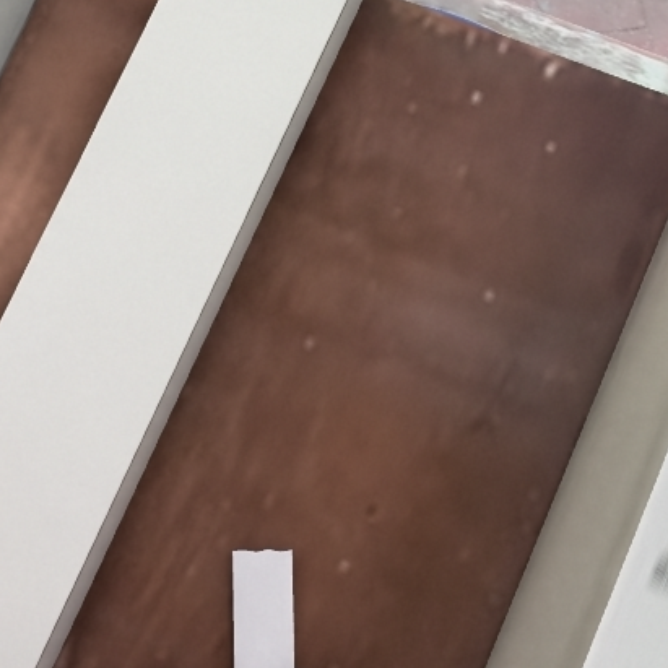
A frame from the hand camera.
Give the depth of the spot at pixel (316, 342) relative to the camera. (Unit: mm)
Roughly 165 mm from the viewpoint.
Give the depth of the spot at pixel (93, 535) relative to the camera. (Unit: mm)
Roughly 141 mm from the viewpoint.
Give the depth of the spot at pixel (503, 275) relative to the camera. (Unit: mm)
Roughly 168 mm from the viewpoint.
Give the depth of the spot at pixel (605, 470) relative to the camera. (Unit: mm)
Roughly 145 mm from the viewpoint.
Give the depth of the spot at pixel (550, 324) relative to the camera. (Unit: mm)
Roughly 167 mm from the viewpoint.
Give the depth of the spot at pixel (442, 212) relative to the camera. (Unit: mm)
Roughly 168 mm from the viewpoint.
